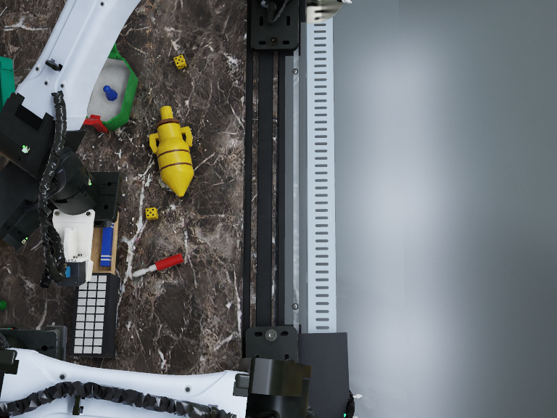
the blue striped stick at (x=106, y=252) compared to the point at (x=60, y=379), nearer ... The point at (x=60, y=379).
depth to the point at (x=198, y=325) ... 106.6 centimeters.
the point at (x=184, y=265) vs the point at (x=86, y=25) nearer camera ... The point at (x=86, y=25).
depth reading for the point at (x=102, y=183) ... 95.8 centimeters.
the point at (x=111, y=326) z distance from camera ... 104.4 centimeters.
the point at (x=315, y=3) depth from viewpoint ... 116.1 centimeters.
